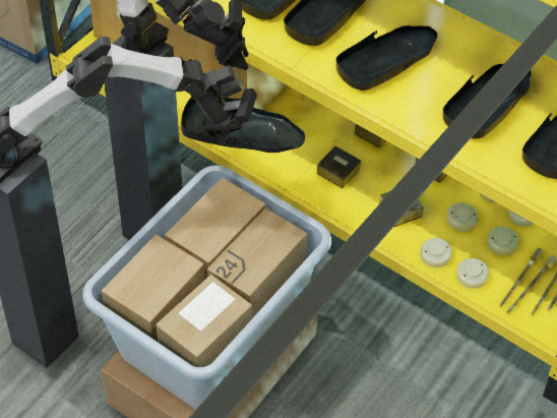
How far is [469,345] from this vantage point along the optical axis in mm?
4049

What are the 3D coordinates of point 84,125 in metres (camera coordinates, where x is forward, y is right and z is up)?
(4.555, -0.657, 0.283)

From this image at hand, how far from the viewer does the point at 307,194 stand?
161.73 inches

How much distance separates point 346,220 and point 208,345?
0.80 m

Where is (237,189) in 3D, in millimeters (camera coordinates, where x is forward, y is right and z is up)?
(3709, -113, 53)

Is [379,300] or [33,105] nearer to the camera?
[33,105]

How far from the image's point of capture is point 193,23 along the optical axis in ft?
11.03

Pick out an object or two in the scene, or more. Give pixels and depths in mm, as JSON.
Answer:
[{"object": "cardboard box", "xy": [204, 225], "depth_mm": 3633}]

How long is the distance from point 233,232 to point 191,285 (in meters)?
0.18

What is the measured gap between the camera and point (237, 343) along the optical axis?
135.10 inches

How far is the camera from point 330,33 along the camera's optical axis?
3719 mm

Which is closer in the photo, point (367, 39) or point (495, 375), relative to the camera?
point (367, 39)

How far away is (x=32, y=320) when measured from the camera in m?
3.79

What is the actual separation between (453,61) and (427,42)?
9.5 cm

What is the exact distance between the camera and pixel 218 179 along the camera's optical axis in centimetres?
379.7

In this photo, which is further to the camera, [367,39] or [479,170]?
[367,39]

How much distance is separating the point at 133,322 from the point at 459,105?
1.04 meters

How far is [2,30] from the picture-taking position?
15.397ft
